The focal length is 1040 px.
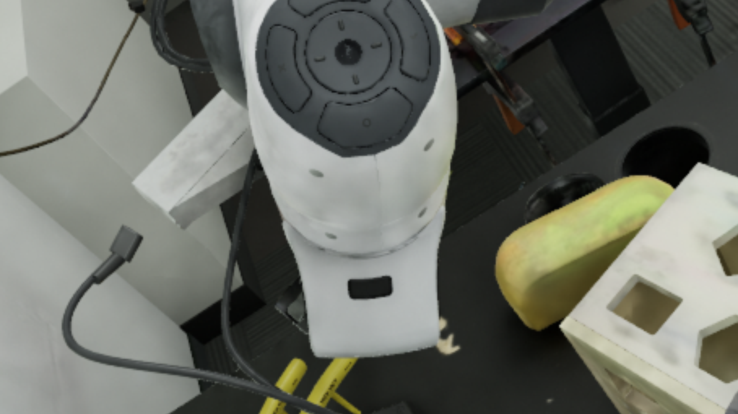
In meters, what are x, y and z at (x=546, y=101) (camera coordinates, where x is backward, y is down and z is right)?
(-2.045, -0.207, 0.349)

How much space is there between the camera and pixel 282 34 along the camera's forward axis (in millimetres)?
381

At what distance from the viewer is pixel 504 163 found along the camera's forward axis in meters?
2.001

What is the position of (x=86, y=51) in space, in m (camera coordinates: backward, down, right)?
(-1.997, -0.301, -0.544)

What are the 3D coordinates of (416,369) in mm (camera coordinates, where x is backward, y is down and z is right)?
(-863, 134, 40)

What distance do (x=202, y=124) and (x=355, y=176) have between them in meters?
0.194

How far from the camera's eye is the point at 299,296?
24.22 inches

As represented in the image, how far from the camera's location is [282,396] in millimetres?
472

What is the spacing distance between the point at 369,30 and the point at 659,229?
13.38 inches

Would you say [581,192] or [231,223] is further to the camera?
[231,223]

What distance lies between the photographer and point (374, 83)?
1.244 feet

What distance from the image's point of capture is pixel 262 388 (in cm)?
47.0

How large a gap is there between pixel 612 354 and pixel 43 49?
4.554 ft

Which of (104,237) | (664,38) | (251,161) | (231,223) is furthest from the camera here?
(231,223)

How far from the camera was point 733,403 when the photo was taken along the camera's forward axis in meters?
0.566

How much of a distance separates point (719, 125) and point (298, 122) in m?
0.577

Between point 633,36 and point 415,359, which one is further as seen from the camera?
point 633,36

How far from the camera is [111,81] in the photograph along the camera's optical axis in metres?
2.025

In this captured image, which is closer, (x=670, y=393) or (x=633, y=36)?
(x=670, y=393)

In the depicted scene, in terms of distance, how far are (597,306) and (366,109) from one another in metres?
0.318

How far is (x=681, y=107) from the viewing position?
0.892 m

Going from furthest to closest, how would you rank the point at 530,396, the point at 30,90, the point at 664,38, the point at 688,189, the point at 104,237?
1. the point at 664,38
2. the point at 104,237
3. the point at 30,90
4. the point at 530,396
5. the point at 688,189

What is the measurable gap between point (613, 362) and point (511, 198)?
318mm
